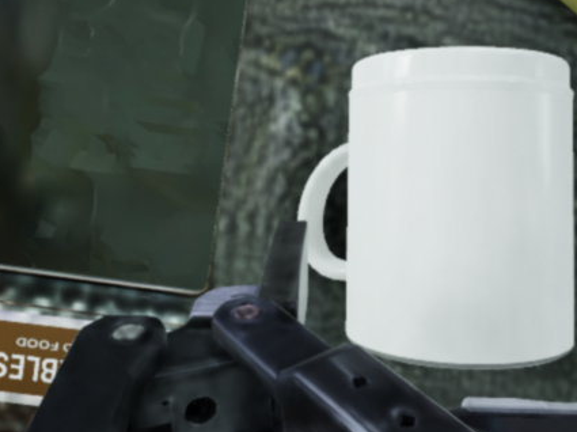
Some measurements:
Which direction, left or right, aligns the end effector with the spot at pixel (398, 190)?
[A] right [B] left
[B]
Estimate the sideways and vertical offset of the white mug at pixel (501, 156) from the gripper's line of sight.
Right 0.7 centimeters, then up 1.8 centimeters
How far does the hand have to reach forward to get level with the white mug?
1.1 centimeters
